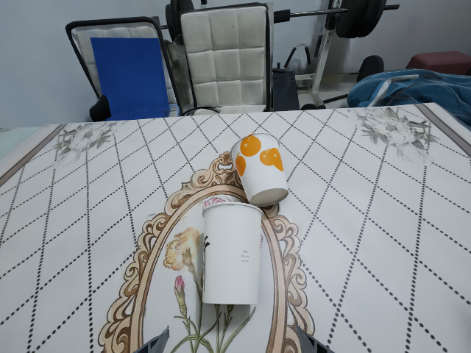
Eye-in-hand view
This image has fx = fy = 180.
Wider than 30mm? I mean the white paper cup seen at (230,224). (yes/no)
Yes
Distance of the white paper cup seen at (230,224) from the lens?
Approximately 183mm.
